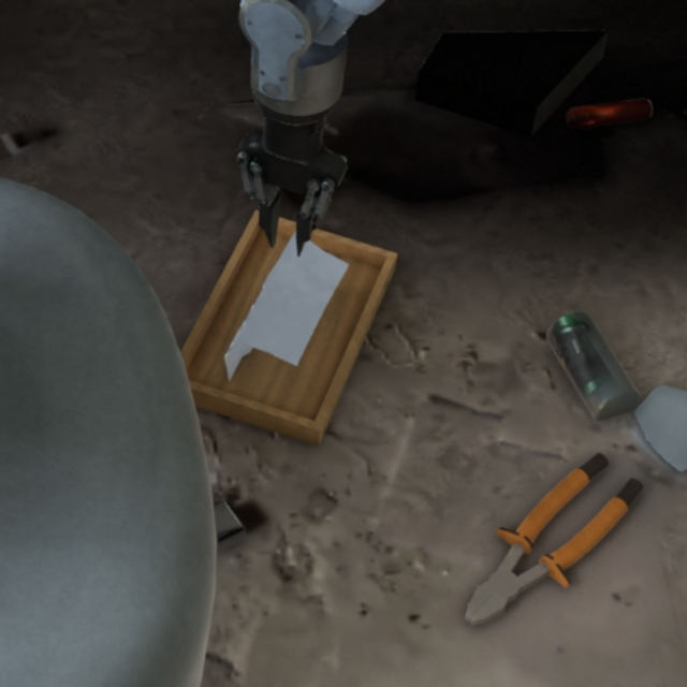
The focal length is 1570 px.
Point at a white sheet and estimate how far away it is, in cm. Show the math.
Pixel: (312, 283)
Endpoints: (255, 302), (312, 332)
Size in pixels = √((312 − 255)² + (332 − 302)²) = 64 px
Physical size ≈ 6.0 cm
Depth = focal length × physical size / size in pixels = 1570 × 6.0 / 64 = 147.2 cm
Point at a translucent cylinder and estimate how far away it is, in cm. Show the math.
Pixel: (594, 359)
Endpoints: (562, 316), (621, 414)
Size in pixels = √((621 − 562)² + (414 − 316)²) = 114 px
Physical size ≈ 10.8 cm
Depth = focal length × physical size / size in pixels = 1570 × 10.8 / 114 = 148.7 cm
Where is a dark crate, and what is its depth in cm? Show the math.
Pixel: (486, 92)
Endpoints: (416, 85), (579, 83)
Size in pixels = √((579 − 416)² + (85 − 83)²) = 163 px
Physical size ≈ 18.6 cm
Depth = focal length × physical size / size in pixels = 1570 × 18.6 / 163 = 179.2 cm
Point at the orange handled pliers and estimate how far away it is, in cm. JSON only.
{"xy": [488, 603], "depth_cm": 132.3}
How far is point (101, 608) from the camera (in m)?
1.026
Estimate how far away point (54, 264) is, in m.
1.196
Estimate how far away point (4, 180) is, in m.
1.267
